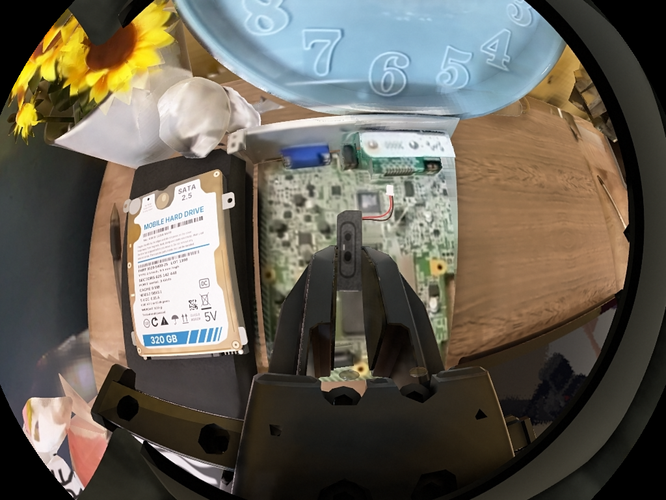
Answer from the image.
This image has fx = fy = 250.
The spot at (139, 68) lies at a distance from the small black electronic module at (348, 278) of about 150 millimetres.
The z-distance from the camera to the spot at (486, 431) is 21 millimetres.
The range from the camera to the white crumpled tissue at (202, 102) is 104 millimetres.
Looking through the camera, the laptop hard drive at (185, 220) is about 116 millimetres away.
Taking depth into account, the white crumpled tissue at (202, 102) and the laptop hard drive at (185, 220) are 65 millimetres apart.
